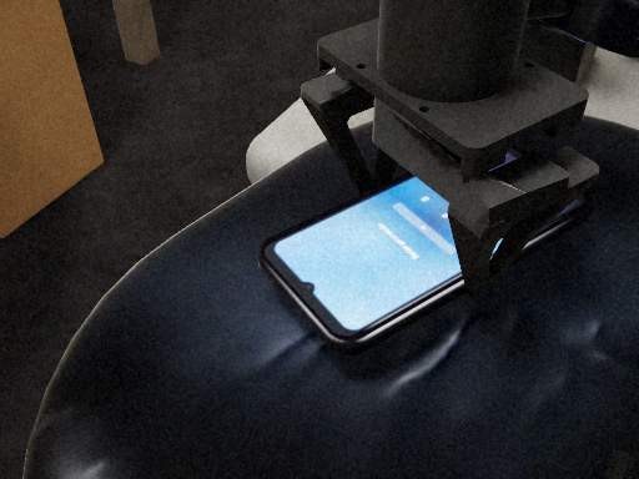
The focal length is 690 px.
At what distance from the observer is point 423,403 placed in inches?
12.19

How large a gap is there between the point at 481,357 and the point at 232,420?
12.0cm

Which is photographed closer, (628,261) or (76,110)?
(628,261)

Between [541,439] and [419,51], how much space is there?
171 millimetres

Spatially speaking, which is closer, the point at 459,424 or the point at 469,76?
the point at 469,76

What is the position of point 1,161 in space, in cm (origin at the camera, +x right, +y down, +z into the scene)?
(-42.8, -10.5, 92.9)

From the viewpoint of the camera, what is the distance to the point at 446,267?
33.0 cm

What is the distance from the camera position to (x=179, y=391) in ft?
1.040

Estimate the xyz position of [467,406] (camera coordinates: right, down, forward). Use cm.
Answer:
(6.6, 7.5, 30.9)

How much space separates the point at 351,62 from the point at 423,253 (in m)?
0.101

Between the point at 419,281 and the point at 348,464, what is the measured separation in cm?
8.9

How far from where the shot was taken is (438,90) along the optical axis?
26.4 cm

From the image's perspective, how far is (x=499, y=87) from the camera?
0.271m

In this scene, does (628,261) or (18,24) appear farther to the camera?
(18,24)

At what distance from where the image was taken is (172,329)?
13.53 inches

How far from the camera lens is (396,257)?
33.5 cm

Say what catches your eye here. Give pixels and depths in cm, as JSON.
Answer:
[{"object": "black smartphone", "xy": [409, 265], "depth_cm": 33.1}]

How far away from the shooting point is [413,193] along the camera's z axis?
0.369 meters
